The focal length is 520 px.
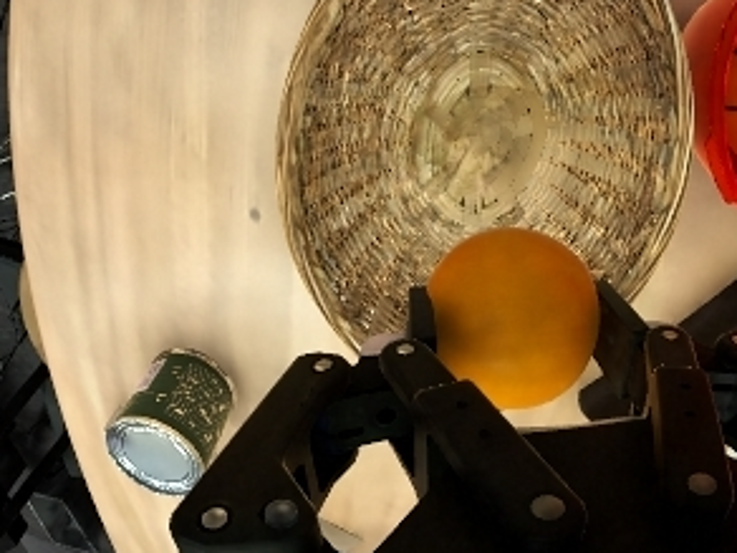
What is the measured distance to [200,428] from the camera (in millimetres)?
294

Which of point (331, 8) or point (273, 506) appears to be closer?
point (273, 506)

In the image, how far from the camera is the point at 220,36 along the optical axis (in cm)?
24.7

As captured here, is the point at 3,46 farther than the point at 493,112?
Yes

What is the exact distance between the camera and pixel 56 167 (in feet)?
0.946

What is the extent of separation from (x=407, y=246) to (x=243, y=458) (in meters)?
0.187

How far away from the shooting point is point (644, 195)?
20.5 centimetres

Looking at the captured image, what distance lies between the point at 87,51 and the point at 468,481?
303 millimetres

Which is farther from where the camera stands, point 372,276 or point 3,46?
point 3,46

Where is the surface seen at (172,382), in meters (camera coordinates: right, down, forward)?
(-0.124, 0.067, 0.306)

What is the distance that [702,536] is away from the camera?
5.9cm

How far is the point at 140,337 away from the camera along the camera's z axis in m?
0.339

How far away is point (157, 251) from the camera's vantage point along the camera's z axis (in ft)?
1.010

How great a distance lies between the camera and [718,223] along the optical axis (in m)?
0.266

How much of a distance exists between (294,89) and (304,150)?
3.1cm

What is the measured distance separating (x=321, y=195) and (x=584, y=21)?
13.7 cm

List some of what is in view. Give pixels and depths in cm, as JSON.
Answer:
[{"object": "wicker basket", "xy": [493, 142], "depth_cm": 24.1}]

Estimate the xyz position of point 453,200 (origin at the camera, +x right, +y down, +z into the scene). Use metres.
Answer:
(0.043, -0.038, 0.256)
